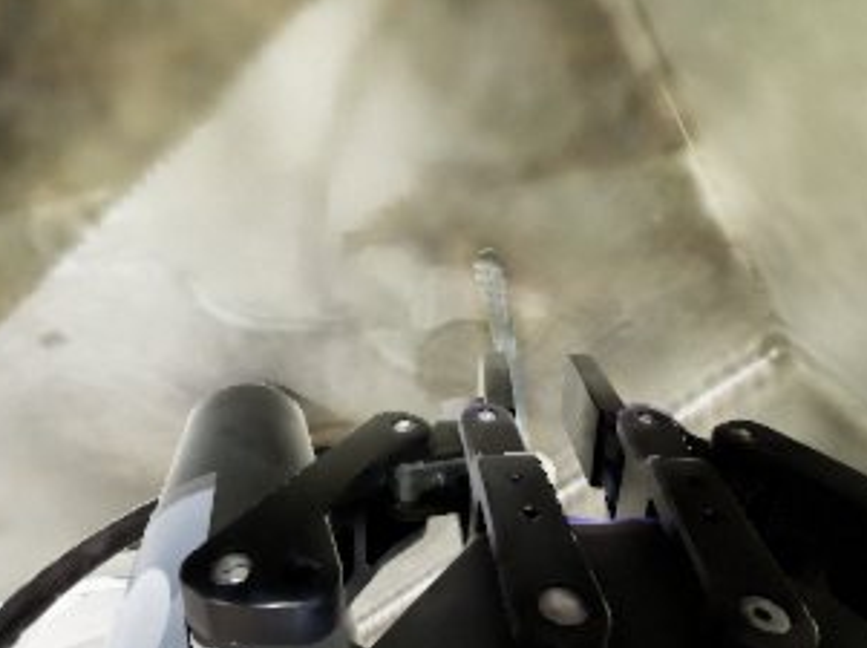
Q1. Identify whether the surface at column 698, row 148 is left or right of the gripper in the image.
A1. Right.

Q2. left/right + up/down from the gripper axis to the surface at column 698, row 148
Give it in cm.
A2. 8 centimetres to the right, 6 centimetres up.

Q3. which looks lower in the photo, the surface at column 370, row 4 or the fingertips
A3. The fingertips.

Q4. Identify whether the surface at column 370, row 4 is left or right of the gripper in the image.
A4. Left.

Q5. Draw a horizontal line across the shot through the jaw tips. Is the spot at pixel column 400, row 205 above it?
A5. Yes.

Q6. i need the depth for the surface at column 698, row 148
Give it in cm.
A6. About 25 centimetres.

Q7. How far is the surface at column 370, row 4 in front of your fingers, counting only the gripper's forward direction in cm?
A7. About 7 centimetres.

